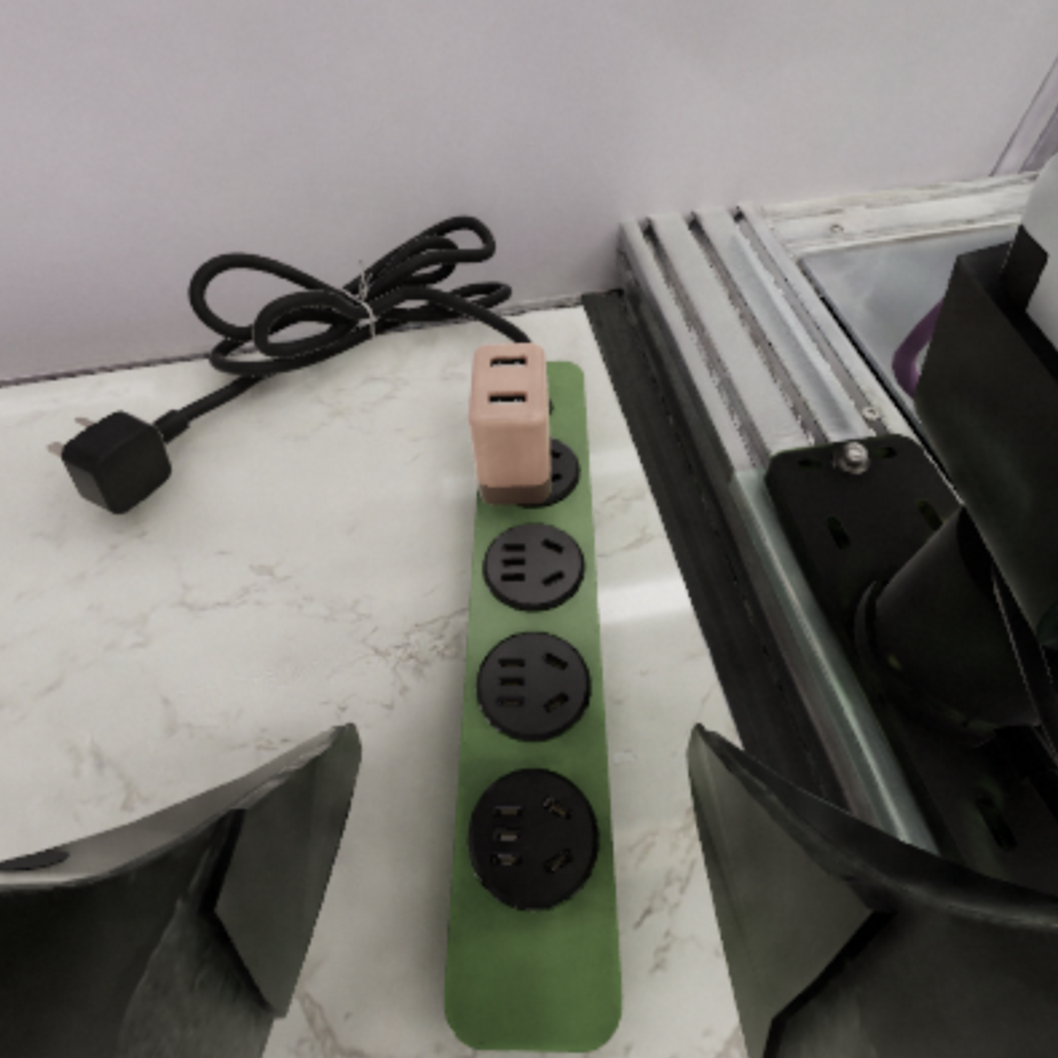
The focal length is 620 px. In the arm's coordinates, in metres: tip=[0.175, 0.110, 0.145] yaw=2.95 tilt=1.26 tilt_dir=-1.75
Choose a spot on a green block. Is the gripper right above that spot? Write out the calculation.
Green block: at (550, 689)
Spot straight below the gripper: (526, 776)
Error right in the image ≈ 0.007 m
Error up in the image ≈ 0.027 m
Image right, in the arm's axes = (cos(yaw), sin(yaw)) = (cos(2.95), sin(2.95)) = (-0.982, 0.190)
Image up, in the arm's axes = (-sin(yaw), cos(yaw)) = (-0.190, -0.982)
Move = error right × image right + error up × image up = 0.007 × (-0.982, 0.190) + 0.027 × (-0.190, -0.982) = (-0.012, -0.025) m
New position = tip + move = (0.175, 0.110) + (-0.012, -0.025) = (0.163, 0.085) m
Distance to move = √((-0.012)² + (-0.025)²) = 0.028 m
Lined up (within 0.02 m)? 0.028 ≥ 0.02, so no
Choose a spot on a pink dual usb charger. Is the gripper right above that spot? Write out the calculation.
Pink dual usb charger: at (502, 440)
Spot straight below the gripper: (526, 776)
Error right in the image ≈ -0.008 m
Error up in the image ≈ 0.098 m
Image right, in the arm's axes = (cos(yaw), sin(yaw)) = (cos(2.95), sin(2.95)) = (-0.982, 0.190)
Image up, in the arm's axes = (-sin(yaw), cos(yaw)) = (-0.190, -0.982)
Move = error right × image right + error up × image up = -0.008 × (-0.982, 0.190) + 0.098 × (-0.190, -0.982) = (-0.011, -0.098) m
New position = tip + move = (0.175, 0.110) + (-0.011, -0.098) = (0.164, 0.012) m
Distance to move = √((-0.011)² + (-0.098)²) = 0.099 m
Lined up (within 0.02 m)? 0.099 ≥ 0.02, so no
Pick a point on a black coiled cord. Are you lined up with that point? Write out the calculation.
Black coiled cord: at (124, 440)
Spot straight below the gripper: (526, 776)
Error right in the image ≈ -0.170 m
Error up in the image ≈ 0.132 m
Image right, in the arm's axes = (cos(yaw), sin(yaw)) = (cos(2.95), sin(2.95)) = (-0.982, 0.190)
Image up, in the arm's axes = (-sin(yaw), cos(yaw)) = (-0.190, -0.982)
Move = error right × image right + error up × image up = -0.170 × (-0.982, 0.190) + 0.132 × (-0.190, -0.982) = (0.142, -0.162) m
New position = tip + move = (0.175, 0.110) + (0.142, -0.162) = (0.317, -0.052) m
Distance to move = √(0.142² + (-0.162)²) = 0.215 m
Lined up (within 0.02 m)? 0.215 ≥ 0.02, so no
